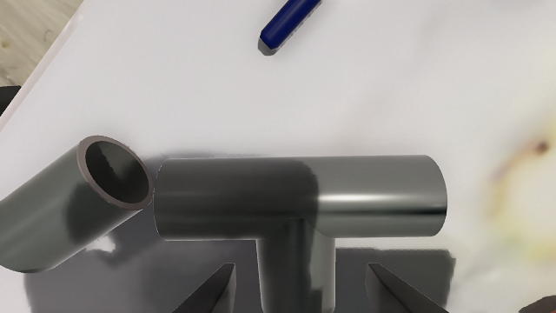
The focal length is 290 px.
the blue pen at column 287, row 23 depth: 9.4 cm
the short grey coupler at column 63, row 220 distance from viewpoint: 8.9 cm
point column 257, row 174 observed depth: 9.3 cm
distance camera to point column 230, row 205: 9.0 cm
